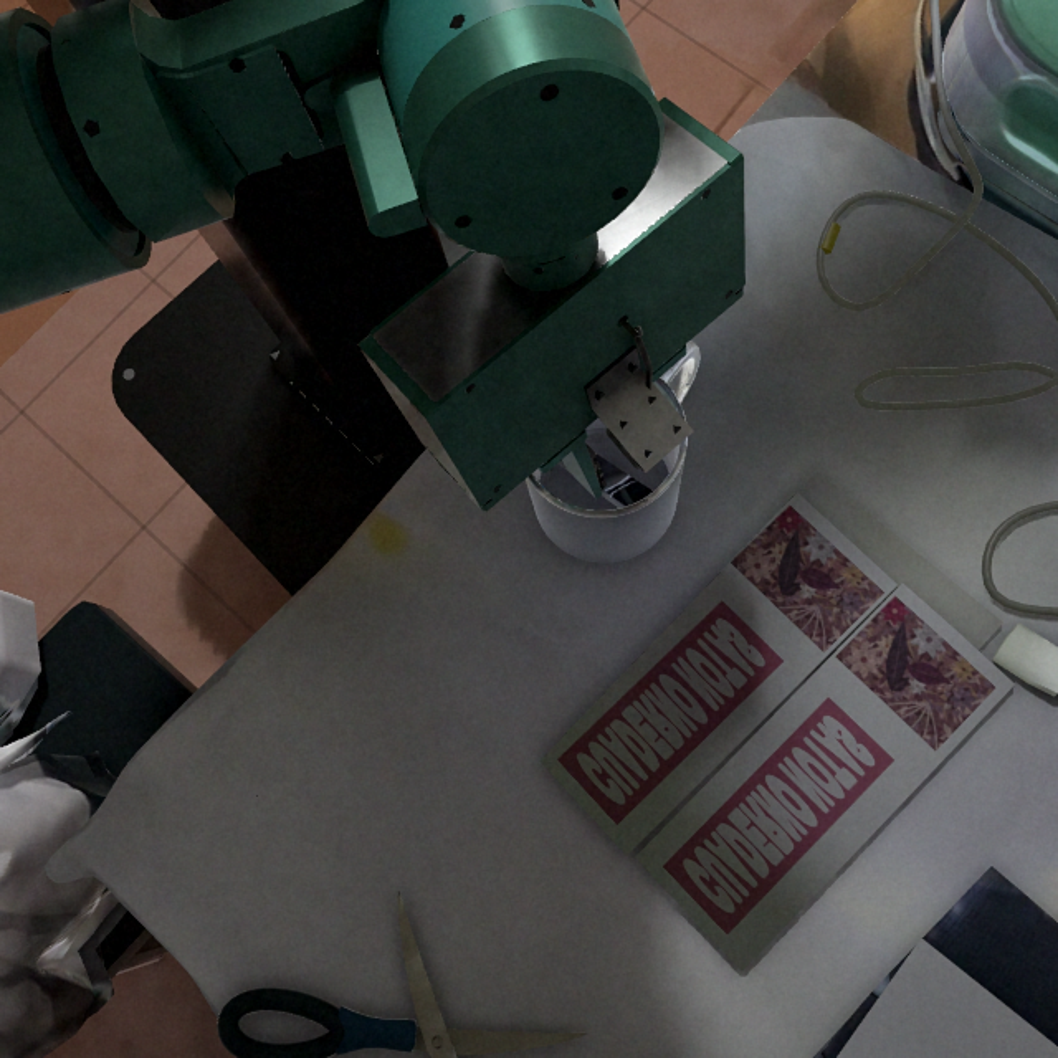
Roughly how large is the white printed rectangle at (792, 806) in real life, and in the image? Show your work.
Actual span ≈ 20.9 cm
Opposite edges: (689, 914), (960, 633)
Span in pixels = √((960 − 689)² + (914 − 633)²) = 390 px
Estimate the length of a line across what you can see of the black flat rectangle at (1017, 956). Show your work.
Actual span ≈ 4.9 cm
Opposite edges: (990, 991), (1051, 915)
Span in pixels = √((1051 − 990)² + (991 − 915)²) = 97 px
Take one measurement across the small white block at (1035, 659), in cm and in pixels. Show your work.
Actual span ≈ 2.5 cm
Opposite edges: (1022, 679), (1048, 641)
Span in pixels = √((1048 − 1022)² + (679 − 641)²) = 46 px
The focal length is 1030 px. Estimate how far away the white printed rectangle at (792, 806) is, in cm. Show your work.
Distance = focal length × actual span / span in pixels = 1030 × 20.9 / 390 = 55.2 cm
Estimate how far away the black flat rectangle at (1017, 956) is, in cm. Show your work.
Distance = focal length × actual span / span in pixels = 1030 × 4.9 / 97 = 52.0 cm
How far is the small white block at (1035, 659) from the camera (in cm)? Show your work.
Distance = focal length × actual span / span in pixels = 1030 × 2.5 / 46 = 56.0 cm
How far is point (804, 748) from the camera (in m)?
0.548
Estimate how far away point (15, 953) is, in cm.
78.7
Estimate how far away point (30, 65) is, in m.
0.227
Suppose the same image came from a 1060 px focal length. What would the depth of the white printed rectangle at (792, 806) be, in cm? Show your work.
Distance = focal length × actual span / span in pixels = 1060 × 20.9 / 390 = 56.8 cm
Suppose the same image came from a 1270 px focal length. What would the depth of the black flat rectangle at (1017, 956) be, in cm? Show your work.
Distance = focal length × actual span / span in pixels = 1270 × 4.9 / 97 = 64.2 cm
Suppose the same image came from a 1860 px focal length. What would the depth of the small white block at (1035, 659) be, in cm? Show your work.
Distance = focal length × actual span / span in pixels = 1860 × 2.5 / 46 = 101.1 cm
